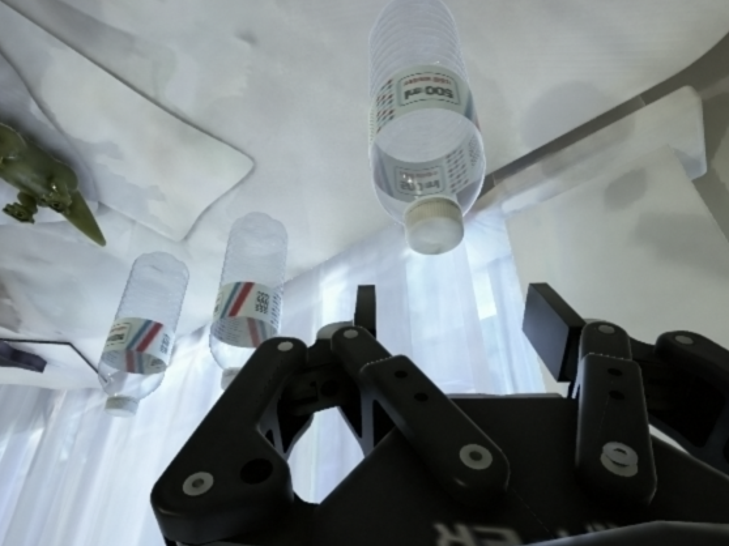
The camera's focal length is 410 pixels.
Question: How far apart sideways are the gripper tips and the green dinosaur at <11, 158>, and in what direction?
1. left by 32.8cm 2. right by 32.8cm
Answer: 1

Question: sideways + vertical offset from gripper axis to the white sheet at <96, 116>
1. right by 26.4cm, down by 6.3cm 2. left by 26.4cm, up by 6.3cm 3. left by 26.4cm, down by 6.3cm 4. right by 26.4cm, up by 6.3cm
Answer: 2

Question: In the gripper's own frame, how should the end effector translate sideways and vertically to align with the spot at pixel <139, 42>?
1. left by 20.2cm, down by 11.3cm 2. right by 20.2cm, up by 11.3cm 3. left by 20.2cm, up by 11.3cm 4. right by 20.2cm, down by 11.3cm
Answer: 3

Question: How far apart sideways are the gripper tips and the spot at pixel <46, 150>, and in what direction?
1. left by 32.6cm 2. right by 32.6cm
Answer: 1

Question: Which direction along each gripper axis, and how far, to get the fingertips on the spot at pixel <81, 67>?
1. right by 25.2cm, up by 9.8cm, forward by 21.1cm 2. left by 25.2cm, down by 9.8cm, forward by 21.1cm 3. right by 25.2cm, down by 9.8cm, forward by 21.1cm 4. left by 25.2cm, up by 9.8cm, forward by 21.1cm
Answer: 4

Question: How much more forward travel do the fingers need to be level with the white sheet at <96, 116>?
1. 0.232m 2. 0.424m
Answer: 1

